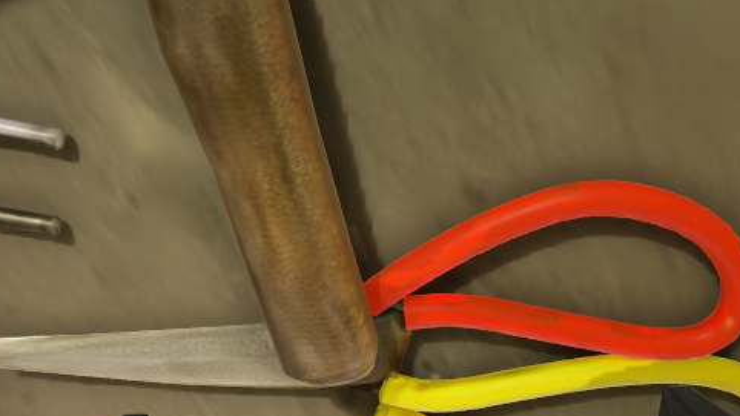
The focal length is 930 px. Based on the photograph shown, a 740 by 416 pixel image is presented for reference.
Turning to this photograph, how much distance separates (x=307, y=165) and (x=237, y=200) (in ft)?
0.056

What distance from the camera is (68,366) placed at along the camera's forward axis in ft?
0.815

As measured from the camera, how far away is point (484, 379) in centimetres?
25.4

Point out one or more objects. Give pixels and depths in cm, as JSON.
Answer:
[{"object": "scissors", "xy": [223, 359], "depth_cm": 24.8}, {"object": "hammer", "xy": [240, 106], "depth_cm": 18.8}, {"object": "thin metal rod", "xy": [33, 134], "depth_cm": 21.6}]

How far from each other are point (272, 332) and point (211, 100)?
6.1 cm

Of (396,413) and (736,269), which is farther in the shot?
(396,413)

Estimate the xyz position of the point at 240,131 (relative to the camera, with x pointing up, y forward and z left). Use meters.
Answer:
(0.016, 0.191, 0.027)

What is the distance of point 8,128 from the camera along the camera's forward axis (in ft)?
0.707

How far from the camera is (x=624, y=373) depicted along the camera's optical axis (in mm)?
249

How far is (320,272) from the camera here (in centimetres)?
20.8

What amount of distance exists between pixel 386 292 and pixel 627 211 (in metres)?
0.063

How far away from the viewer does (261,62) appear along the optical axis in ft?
0.605

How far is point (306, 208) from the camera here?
0.201 m

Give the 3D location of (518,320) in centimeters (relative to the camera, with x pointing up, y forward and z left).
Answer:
(-2.9, 24.0, -3.8)

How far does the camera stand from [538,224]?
22.6 centimetres

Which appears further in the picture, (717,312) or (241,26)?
(717,312)

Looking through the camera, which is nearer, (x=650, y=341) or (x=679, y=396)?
(x=679, y=396)

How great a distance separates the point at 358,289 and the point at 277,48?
62 millimetres
